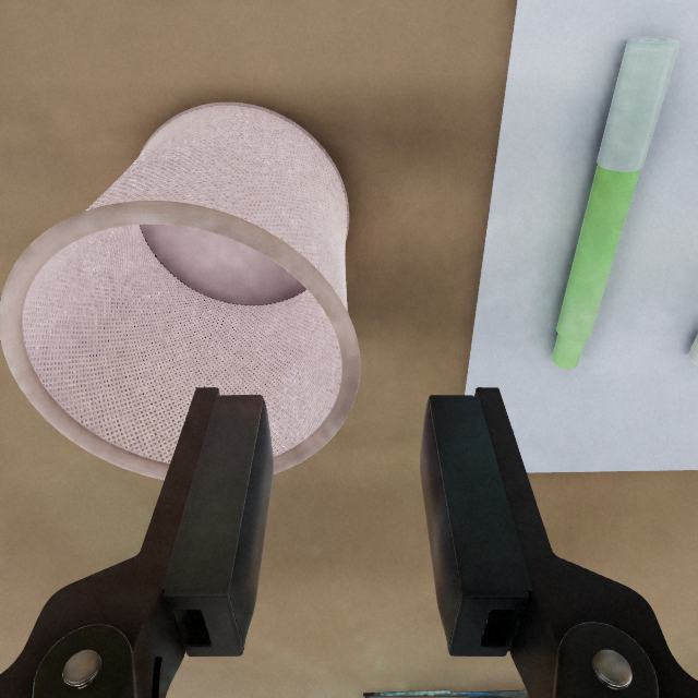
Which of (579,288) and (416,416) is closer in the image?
(579,288)

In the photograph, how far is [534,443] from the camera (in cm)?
29.1

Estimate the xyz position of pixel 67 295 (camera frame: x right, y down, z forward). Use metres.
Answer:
(-0.081, -0.016, 0.159)

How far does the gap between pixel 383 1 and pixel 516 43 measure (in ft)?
0.147

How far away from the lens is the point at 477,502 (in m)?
0.095

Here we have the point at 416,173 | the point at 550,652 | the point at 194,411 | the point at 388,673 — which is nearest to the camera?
the point at 550,652

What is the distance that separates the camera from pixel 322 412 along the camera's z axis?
160mm

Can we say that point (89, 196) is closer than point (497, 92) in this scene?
No

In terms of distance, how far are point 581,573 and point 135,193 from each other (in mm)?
119

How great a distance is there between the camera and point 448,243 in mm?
224

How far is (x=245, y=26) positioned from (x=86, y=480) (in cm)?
25.2

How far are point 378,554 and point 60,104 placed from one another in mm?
301

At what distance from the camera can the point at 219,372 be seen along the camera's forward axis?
0.200m

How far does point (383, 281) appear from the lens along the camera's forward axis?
0.769 feet

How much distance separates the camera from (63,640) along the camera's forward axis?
0.238ft

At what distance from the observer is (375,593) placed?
387mm

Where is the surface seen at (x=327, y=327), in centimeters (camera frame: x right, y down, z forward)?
(-0.7, -0.7, 18.9)
